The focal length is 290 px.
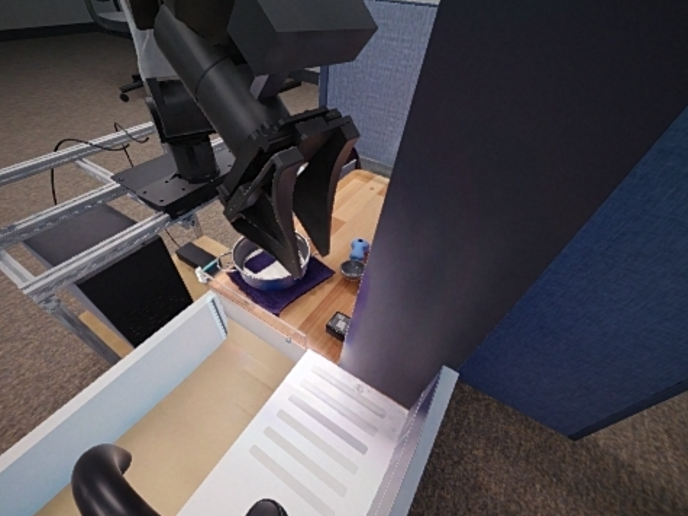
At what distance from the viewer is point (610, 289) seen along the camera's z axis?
1.707ft

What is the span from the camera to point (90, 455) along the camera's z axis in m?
0.110

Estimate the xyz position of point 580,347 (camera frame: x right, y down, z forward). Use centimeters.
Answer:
(47.1, 18.7, 59.8)

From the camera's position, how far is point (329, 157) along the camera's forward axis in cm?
24.0

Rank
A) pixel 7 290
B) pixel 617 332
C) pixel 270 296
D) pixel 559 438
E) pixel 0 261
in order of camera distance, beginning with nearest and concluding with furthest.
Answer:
pixel 270 296, pixel 0 261, pixel 617 332, pixel 559 438, pixel 7 290

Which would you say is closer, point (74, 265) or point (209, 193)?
point (74, 265)

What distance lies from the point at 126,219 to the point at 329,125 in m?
0.549

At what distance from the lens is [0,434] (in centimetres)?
59.7

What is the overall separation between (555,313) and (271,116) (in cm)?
63.6

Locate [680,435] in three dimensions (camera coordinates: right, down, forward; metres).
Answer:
(0.875, 0.476, 0.771)

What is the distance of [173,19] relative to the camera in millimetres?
200

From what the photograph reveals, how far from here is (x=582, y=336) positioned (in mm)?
585

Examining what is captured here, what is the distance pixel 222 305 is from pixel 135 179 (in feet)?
1.064

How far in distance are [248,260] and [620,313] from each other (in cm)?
64.1

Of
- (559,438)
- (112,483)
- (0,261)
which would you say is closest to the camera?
(112,483)

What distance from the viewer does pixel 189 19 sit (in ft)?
0.580

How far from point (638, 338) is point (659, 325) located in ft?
0.134

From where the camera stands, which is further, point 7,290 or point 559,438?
point 7,290

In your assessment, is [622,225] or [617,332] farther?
[617,332]

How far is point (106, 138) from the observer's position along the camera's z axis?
2.016ft

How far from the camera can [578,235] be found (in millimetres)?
503

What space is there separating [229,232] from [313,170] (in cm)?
107.1

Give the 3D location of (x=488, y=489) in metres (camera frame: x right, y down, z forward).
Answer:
(0.325, 0.537, 0.631)
